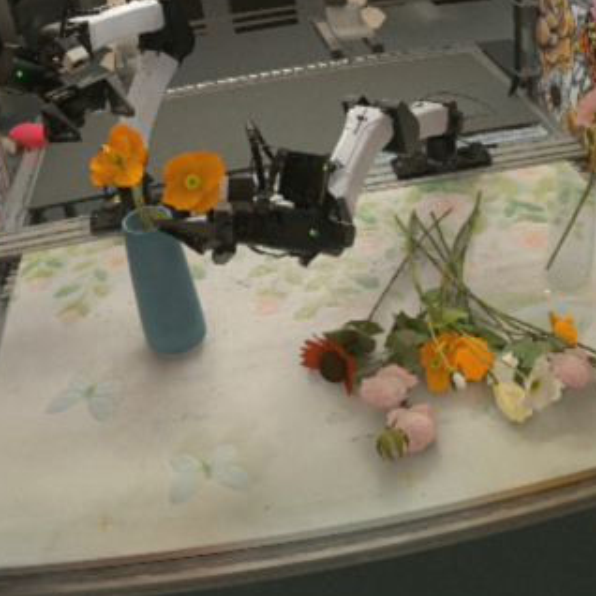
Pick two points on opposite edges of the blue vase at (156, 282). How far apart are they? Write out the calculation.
Real size ≈ 8.4 cm
Edges: (133, 288), (191, 274)
Apparent size = √((191 - 133)² + (288 - 274)²) = 60 px
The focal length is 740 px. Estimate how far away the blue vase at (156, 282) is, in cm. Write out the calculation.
Depth = focal length · real size / apparent size = 740 · 8.4 / 60 = 103.6 cm
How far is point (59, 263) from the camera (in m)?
1.355
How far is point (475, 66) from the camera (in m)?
1.796
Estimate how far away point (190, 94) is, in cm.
191.5
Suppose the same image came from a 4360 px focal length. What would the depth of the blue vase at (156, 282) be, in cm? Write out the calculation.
Depth = focal length · real size / apparent size = 4360 · 8.4 / 60 = 610.4 cm
